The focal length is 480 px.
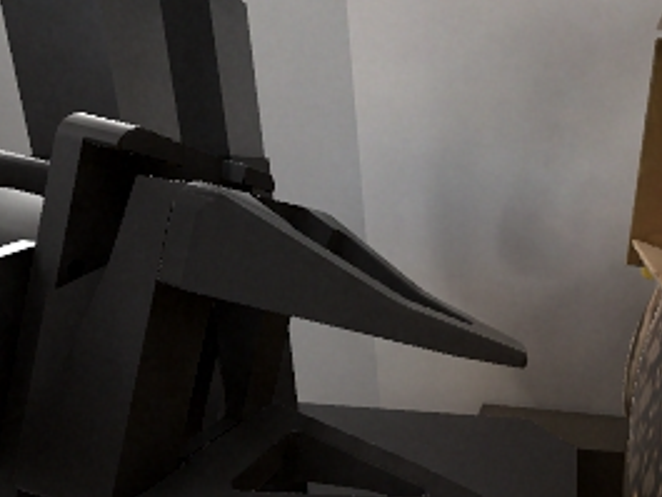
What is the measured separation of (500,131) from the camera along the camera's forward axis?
0.79 metres

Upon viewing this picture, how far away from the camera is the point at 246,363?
0.15 metres

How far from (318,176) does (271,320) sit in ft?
2.79

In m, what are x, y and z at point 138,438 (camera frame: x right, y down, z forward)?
(-0.037, 0.039, 0.109)

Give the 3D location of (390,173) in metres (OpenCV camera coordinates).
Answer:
(0.121, -0.138, 0.905)

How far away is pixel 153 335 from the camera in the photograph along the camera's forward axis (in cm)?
10.5

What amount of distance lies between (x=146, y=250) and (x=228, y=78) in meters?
0.35

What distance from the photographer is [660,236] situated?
0.38 metres

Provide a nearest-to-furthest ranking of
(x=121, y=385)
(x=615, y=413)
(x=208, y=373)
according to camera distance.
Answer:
(x=121, y=385) < (x=208, y=373) < (x=615, y=413)

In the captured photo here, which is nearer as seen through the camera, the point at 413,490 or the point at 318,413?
the point at 413,490

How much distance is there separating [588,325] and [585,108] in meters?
0.36

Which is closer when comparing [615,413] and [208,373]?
[208,373]

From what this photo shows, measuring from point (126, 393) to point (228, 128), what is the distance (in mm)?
339

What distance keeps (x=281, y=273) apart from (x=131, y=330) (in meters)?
0.03

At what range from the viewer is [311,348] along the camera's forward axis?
106.0 centimetres

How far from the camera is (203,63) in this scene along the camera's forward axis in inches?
16.47

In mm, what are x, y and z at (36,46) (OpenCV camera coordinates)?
(-169, -121, 357)

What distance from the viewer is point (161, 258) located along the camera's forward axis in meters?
0.10

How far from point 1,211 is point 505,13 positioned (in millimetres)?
807

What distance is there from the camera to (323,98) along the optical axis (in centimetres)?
95.9

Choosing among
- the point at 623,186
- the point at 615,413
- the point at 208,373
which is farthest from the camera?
the point at 615,413

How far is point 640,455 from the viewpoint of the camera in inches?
17.55

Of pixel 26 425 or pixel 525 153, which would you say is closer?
pixel 26 425
